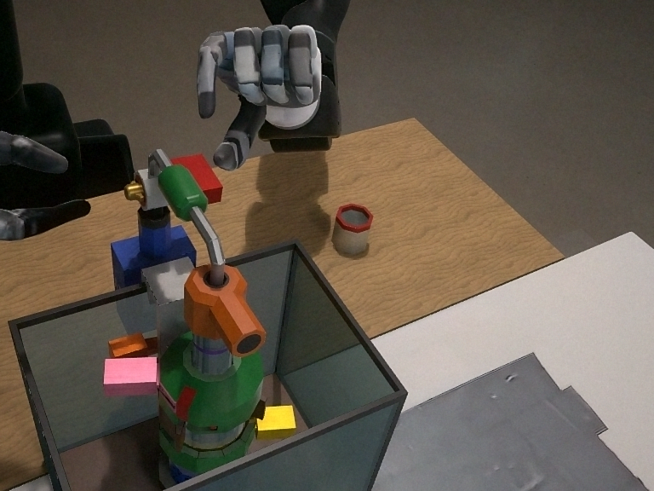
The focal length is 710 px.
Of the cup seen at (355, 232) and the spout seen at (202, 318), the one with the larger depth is the cup.
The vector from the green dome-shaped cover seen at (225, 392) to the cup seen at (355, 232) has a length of thirty-three centimetres.
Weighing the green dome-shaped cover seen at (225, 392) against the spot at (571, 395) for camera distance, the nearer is the green dome-shaped cover seen at (225, 392).
